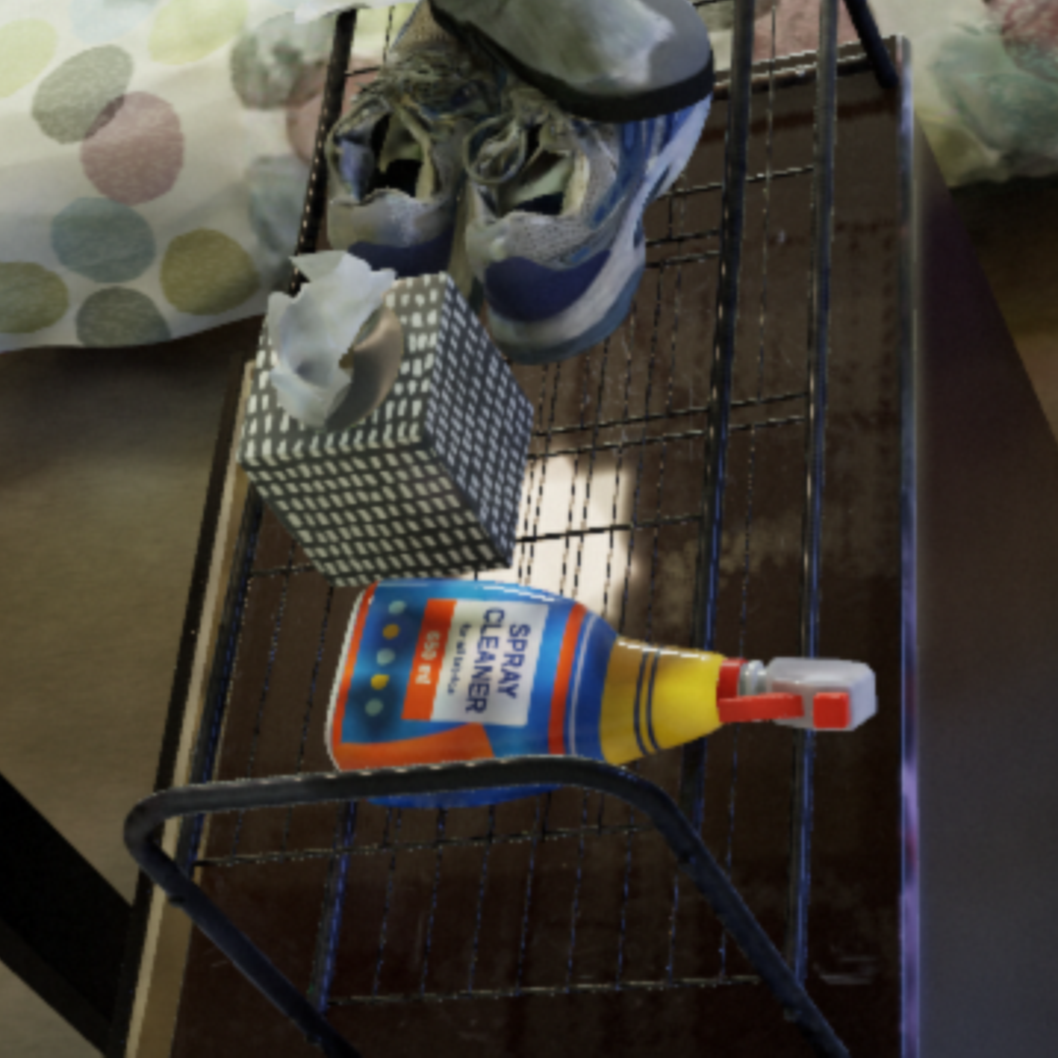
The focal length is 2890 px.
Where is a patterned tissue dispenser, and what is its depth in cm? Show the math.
Position in the image: (366, 393)
Opposite edges: (365, 582), (405, 277)
Span in pixels = sqrt((405 - 365)**2 + (582 - 277)**2) = 308 px
True span ~ 17.8 cm
Distance from the camera = focal length * true span / span in pixels = 2890 * 17.8 / 308 = 167.0 cm
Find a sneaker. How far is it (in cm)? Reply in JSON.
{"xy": [534, 190], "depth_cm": 168.3}
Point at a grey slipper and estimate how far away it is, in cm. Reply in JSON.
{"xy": [587, 63], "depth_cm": 164.7}
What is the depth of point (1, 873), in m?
2.360
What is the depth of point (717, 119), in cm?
219.6
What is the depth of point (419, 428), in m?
1.516
